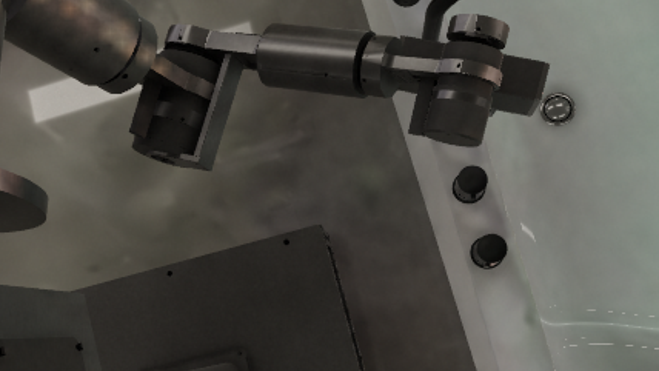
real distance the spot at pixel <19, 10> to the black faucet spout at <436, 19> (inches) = 23
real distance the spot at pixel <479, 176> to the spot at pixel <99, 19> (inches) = 24
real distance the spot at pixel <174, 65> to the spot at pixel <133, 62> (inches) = 3
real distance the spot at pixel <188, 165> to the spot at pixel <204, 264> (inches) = 21
